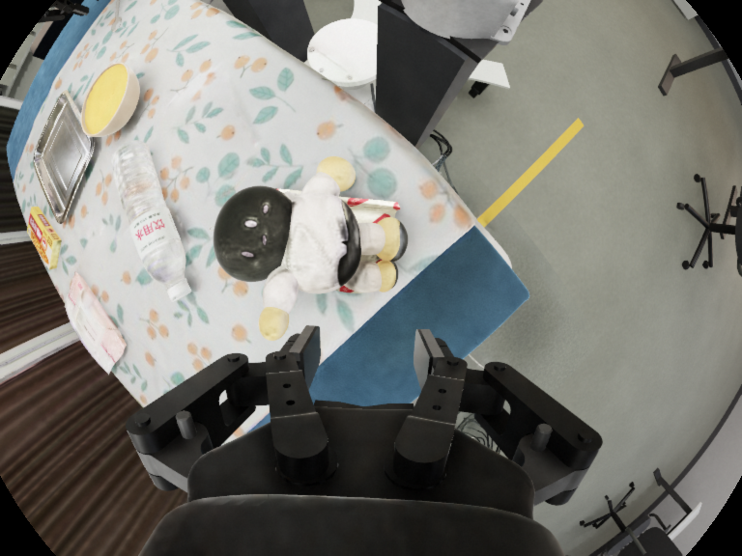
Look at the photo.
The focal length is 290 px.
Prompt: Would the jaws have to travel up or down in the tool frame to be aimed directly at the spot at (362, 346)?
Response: It's down.

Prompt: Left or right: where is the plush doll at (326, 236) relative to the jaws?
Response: The answer is left.

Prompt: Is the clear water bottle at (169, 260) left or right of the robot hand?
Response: Hmm, left.

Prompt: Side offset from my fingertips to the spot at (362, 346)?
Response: Just about 1.0 cm to the left.

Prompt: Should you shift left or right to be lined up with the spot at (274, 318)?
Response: Left for the spot at (274, 318).

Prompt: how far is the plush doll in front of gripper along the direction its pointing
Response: About 8.5 cm, forward only.

